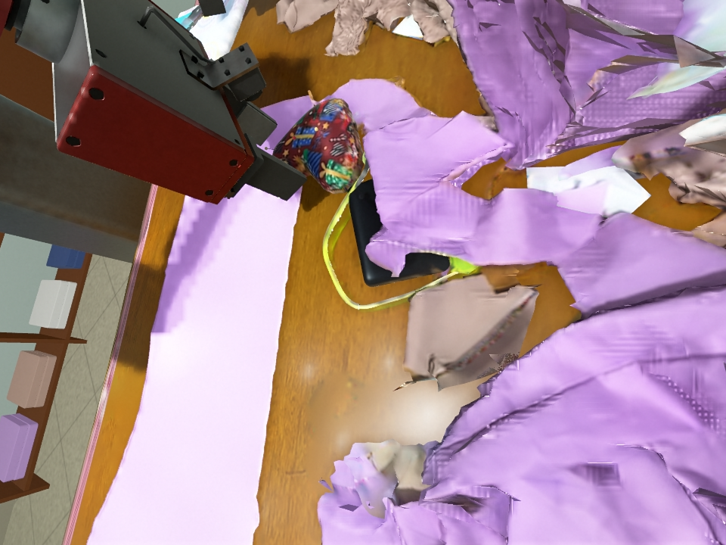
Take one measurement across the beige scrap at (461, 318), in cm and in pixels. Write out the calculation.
Actual size: about 6.6 cm
Edge pixels: (449, 280), (481, 378)
Apparent size = sqrt((481 - 449)^2 + (378 - 280)^2) = 103 px
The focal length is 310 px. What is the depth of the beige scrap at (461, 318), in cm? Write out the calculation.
Depth = focal length * actual size / apparent size = 310 * 6.6 / 103 = 19.9 cm
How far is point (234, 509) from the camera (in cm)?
25.1
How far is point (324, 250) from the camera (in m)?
0.263
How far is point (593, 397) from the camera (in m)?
0.140
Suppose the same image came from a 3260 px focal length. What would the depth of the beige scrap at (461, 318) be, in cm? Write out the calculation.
Depth = focal length * actual size / apparent size = 3260 * 6.6 / 103 = 208.9 cm
